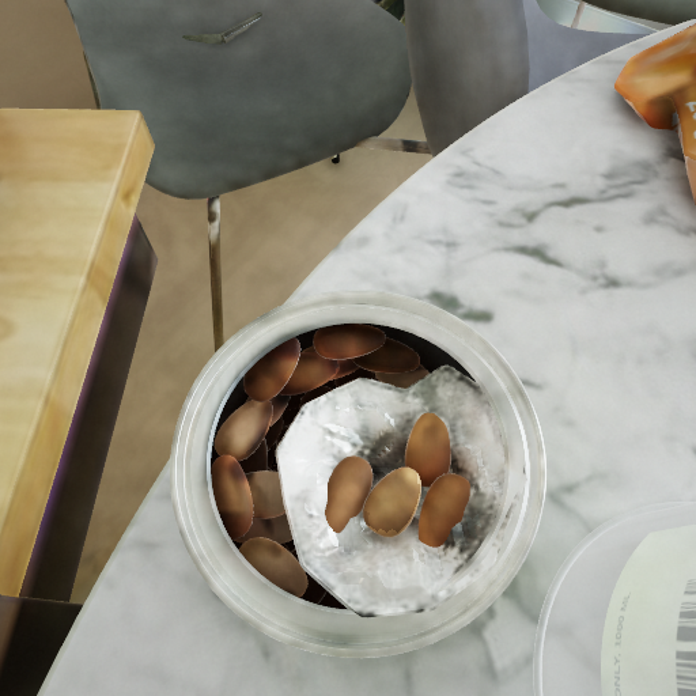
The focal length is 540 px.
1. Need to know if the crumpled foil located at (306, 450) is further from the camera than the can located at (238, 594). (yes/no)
yes
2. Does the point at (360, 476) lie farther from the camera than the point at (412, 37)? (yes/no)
no
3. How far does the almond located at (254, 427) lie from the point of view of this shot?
about 0.140 metres
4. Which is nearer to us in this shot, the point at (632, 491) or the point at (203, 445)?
the point at (203, 445)
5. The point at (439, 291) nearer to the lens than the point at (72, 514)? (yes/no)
yes
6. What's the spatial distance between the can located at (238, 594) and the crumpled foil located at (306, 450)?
about 0.036 metres
